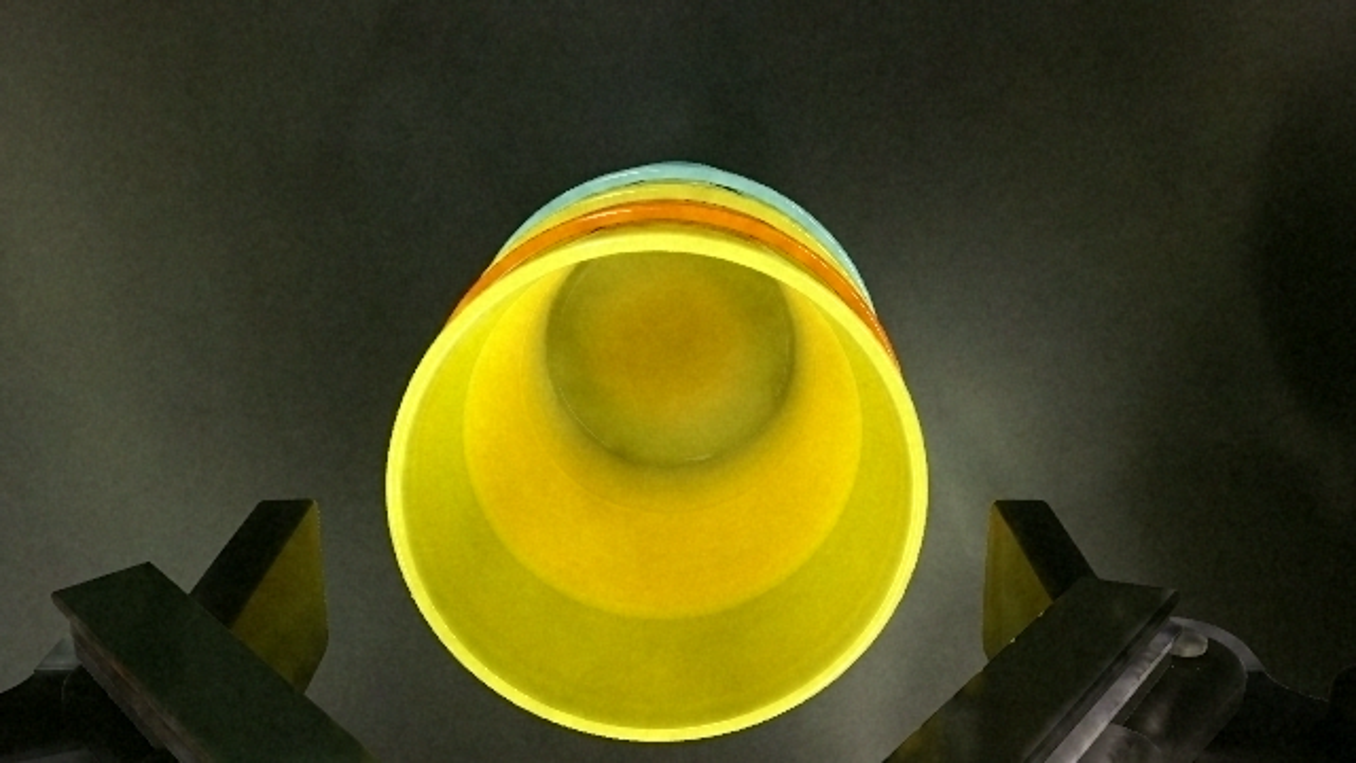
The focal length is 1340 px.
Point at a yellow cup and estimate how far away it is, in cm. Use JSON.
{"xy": [560, 482], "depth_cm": 25.4}
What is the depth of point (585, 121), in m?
0.32
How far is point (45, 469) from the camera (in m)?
0.35
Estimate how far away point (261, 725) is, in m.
0.10
